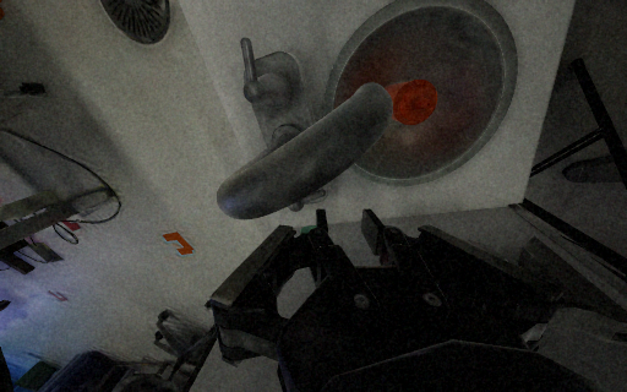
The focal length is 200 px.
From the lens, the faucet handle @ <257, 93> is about 14.3 centimetres away.
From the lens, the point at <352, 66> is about 19.4 centimetres away.
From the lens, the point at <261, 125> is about 20.6 centimetres away.
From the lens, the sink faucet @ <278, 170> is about 6.1 centimetres away.
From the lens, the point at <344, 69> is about 18.0 centimetres away.
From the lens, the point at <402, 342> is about 6.2 centimetres away.
